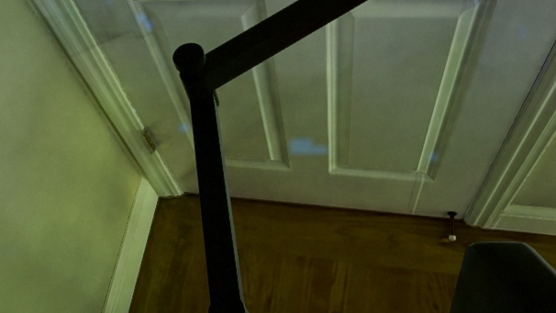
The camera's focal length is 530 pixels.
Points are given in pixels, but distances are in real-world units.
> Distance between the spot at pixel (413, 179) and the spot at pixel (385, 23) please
Best guess: 548 millimetres.
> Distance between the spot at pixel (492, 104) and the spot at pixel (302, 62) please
Best guess: 363 millimetres.
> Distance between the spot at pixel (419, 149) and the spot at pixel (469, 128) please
Best guess: 125 millimetres.
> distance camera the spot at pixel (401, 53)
I'd say 971 millimetres.
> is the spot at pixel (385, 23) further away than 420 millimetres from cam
Yes
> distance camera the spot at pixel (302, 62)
The spot at pixel (302, 62) sits about 1022 millimetres away.
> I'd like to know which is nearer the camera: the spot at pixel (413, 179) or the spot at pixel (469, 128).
The spot at pixel (469, 128) is nearer the lens.
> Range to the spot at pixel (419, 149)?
Estimated at 1236 millimetres.
